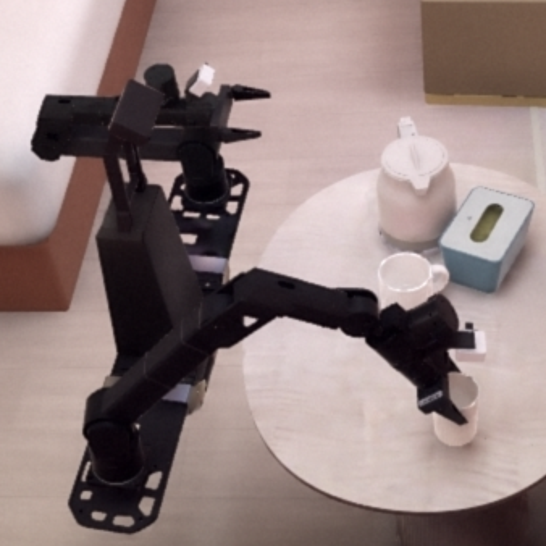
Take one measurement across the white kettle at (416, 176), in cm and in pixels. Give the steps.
Physical size ≈ 21.5 cm
Opposite edges: (416, 129), (416, 250)
Apparent size = 250 − 129 = 121 px
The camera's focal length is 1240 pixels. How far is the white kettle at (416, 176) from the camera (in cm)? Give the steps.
Distance from the camera = focal length × physical size ÷ apparent size = 1240 × 21.5 ÷ 121 = 220.3 cm
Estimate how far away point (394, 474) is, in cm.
193.5
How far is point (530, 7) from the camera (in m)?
3.408
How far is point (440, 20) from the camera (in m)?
3.500
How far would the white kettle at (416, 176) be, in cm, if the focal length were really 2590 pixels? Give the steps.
Distance from the camera = focal length × physical size ÷ apparent size = 2590 × 21.5 ÷ 121 = 460.2 cm
